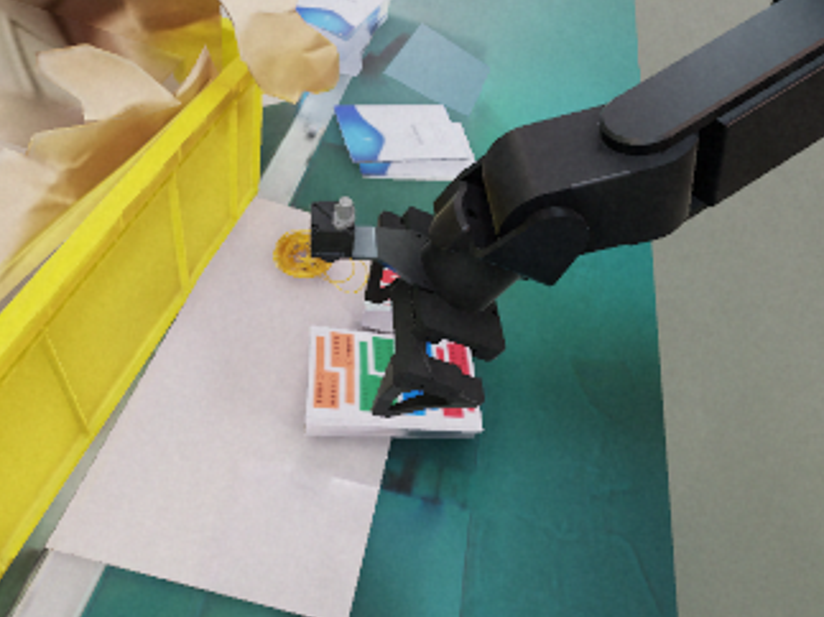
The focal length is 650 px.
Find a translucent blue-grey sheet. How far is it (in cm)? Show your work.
Position in the image: (427, 54)
Endpoints: (403, 48), (479, 91)
Apparent size = √((479 - 403)² + (91 - 48)²) = 87 px
Physical size ≈ 12.2 cm
Distance = focal length · physical size / apparent size = 650 · 12.2 / 87 = 91.1 cm
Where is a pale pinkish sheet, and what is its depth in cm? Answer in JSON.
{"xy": [228, 475], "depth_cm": 47.1}
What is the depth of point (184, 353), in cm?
52.6
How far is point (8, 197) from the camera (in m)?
0.369
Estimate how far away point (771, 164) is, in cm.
37.5
